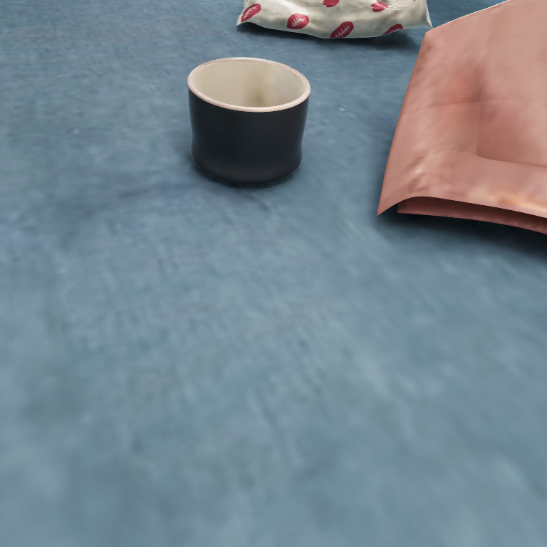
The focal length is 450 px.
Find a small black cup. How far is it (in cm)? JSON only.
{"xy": [268, 110], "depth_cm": 18.9}
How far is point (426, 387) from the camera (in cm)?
14.8
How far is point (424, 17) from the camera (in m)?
0.342
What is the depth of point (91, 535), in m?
0.111
